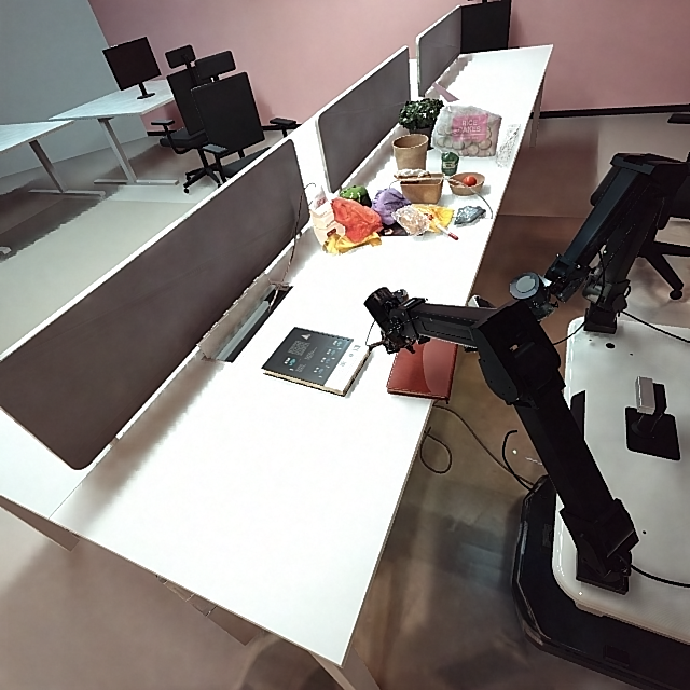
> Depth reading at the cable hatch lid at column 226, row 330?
1.27 m
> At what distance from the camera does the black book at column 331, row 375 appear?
1.05 m
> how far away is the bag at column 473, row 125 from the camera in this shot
1.85 m
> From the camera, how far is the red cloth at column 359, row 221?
1.52 m
